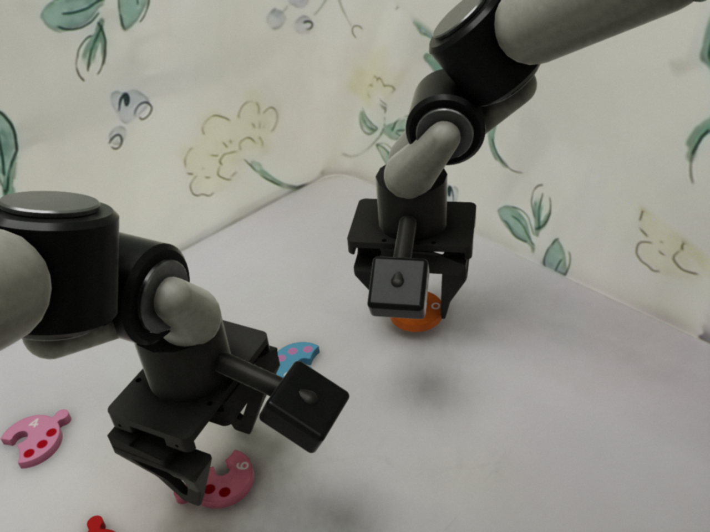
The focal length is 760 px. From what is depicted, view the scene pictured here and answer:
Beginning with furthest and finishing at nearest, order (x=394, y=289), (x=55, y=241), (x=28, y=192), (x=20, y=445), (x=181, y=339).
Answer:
(x=20, y=445) > (x=394, y=289) > (x=181, y=339) > (x=28, y=192) > (x=55, y=241)

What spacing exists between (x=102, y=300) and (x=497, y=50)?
0.989 feet

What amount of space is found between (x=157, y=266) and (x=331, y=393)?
140mm

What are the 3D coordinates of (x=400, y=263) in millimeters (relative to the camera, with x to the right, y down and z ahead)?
(34, -2, 566)

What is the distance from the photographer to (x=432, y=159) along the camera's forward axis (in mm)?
551

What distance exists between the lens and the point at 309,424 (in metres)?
0.459

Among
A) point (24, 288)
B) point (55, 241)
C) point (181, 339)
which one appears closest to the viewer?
point (24, 288)

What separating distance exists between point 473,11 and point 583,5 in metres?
0.085

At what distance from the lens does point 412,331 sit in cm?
68.1

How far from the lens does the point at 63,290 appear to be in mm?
350

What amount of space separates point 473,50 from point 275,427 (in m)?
0.277

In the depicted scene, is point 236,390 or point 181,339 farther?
point 236,390

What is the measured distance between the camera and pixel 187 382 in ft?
1.570

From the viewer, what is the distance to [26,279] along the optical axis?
32.0 cm

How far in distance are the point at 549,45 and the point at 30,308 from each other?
337 millimetres

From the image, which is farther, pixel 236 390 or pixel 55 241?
pixel 236 390

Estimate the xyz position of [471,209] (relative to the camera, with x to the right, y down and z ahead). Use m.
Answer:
(0.099, -0.048, 0.645)

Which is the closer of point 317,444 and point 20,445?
point 317,444

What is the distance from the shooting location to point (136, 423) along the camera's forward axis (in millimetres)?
479

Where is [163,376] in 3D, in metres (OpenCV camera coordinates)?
(-0.120, 0.069, 0.475)

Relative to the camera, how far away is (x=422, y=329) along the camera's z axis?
0.679 m

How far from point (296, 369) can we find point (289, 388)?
1.5 centimetres

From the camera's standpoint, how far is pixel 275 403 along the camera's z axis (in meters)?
0.460
